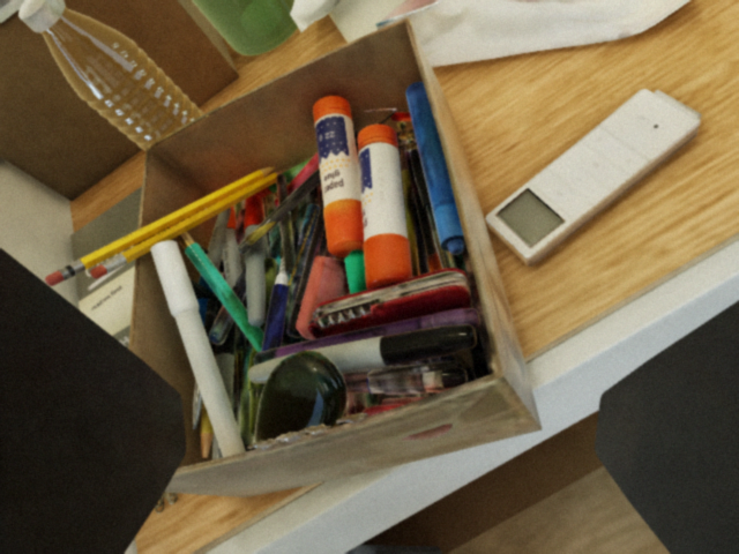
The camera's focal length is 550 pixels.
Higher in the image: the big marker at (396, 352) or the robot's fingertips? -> the big marker at (396, 352)
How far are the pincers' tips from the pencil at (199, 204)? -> 29.9 cm
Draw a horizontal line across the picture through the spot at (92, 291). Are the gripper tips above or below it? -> below
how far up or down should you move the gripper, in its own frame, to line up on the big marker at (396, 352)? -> 5.7 cm down
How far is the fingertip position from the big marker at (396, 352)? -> 17.9 cm
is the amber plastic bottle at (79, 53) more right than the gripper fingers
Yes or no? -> no
